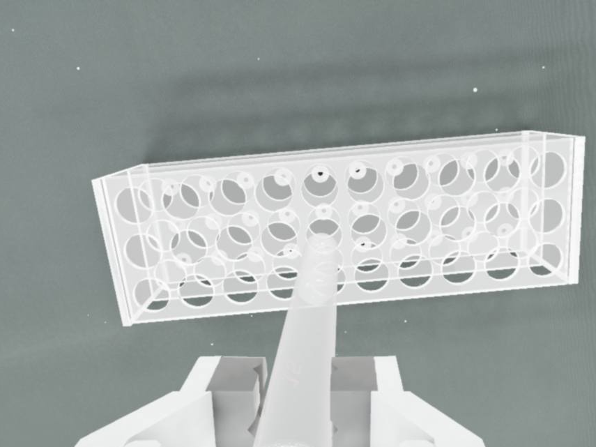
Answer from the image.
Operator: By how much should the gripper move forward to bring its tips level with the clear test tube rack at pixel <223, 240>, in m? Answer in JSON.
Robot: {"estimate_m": 0.190}
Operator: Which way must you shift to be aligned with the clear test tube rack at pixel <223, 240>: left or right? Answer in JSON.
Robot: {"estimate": "left"}
